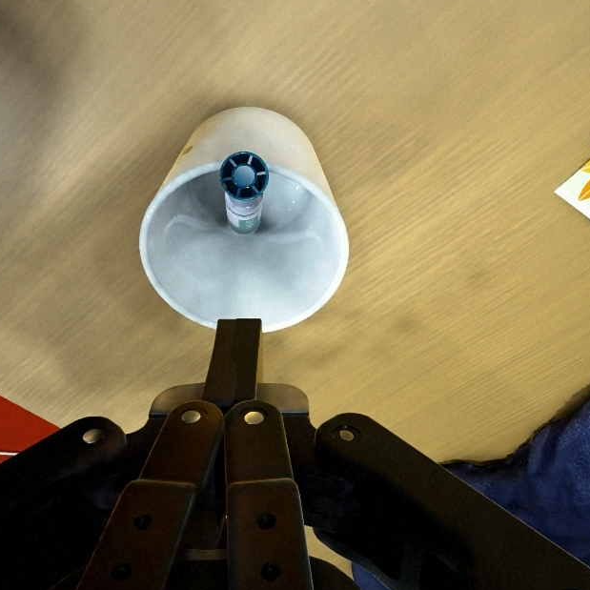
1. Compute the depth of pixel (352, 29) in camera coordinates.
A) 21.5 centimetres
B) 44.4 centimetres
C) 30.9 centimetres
C
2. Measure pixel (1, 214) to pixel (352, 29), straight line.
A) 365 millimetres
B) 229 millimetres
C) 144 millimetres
B
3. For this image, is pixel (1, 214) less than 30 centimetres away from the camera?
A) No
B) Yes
A
